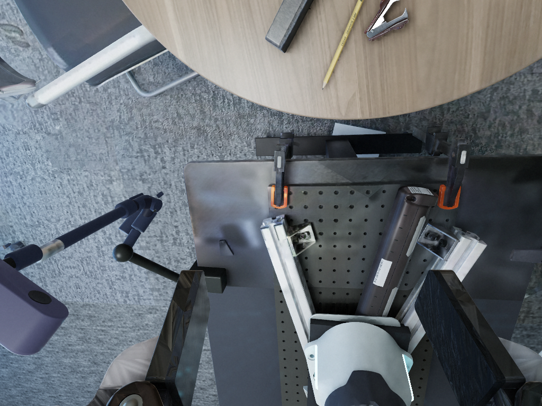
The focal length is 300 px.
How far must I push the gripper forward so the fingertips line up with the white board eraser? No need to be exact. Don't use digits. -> sixteen inches
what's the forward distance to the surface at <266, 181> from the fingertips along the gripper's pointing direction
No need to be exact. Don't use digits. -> fourteen inches
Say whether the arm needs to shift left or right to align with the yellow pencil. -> right
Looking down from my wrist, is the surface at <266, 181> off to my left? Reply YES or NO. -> YES
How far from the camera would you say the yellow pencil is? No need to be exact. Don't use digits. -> eighteen inches
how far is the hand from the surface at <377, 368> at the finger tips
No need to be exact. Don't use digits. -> seventeen inches
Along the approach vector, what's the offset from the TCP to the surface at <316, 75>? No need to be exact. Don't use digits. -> seventeen inches
